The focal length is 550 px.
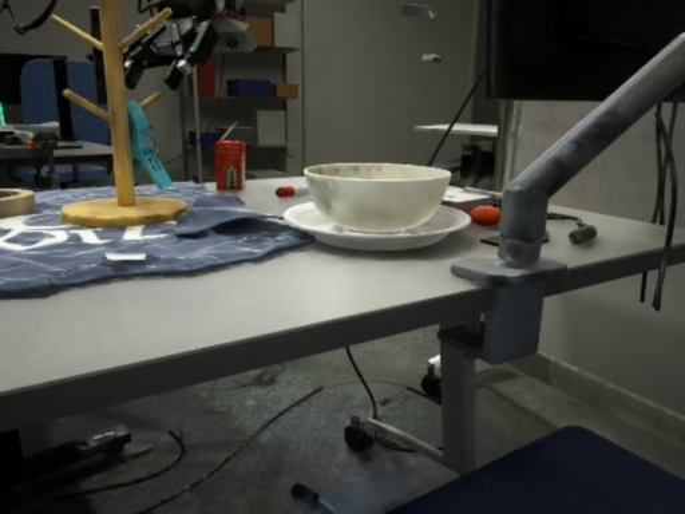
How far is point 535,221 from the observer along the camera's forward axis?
1.595ft

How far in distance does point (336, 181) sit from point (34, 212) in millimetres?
466

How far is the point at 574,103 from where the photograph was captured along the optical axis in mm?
1469

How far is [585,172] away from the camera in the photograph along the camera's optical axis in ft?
4.818

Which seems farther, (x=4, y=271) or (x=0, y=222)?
(x=0, y=222)

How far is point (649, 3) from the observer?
740 millimetres

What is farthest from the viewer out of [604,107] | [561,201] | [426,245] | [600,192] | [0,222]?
[561,201]

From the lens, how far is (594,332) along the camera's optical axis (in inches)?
59.35

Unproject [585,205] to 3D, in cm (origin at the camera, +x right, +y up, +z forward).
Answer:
(65.1, 13.8, 148.1)

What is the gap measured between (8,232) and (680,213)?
52.42 inches

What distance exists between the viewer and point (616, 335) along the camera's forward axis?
145.4 cm

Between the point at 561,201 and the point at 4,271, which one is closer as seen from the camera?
the point at 4,271

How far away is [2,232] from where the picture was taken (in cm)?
65.4

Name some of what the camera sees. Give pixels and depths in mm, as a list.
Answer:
- wooden holder (90,210): 719 mm
- white bowl (380,190): 592 mm
- teal clip (142,137): 756 mm
- dark adapter (588,233): 646 mm
- small red carton (233,157): 995 mm

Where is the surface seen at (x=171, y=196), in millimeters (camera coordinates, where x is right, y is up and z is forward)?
(-285, 102, 922)

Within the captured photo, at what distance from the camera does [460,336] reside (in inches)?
22.05

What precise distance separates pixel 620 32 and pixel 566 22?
98mm

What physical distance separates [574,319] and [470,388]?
2.141ft
